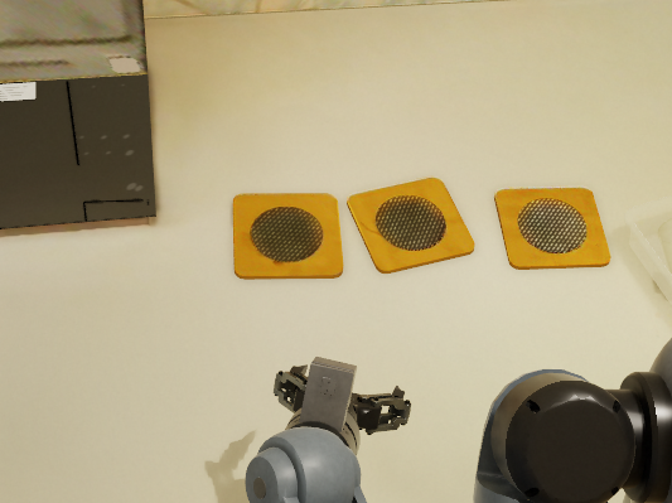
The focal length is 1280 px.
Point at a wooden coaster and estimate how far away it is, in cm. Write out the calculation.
Pixel: (308, 248)
Edge pixels: (233, 236), (341, 236)
Apparent size = 341 - 233 = 108 px
Physical size ≈ 14.8 cm
Depth = focal length · physical size / apparent size = 1280 · 14.8 / 108 = 175.4 cm
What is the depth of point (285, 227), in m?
1.767
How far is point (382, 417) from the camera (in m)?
1.375
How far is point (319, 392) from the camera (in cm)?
120.9
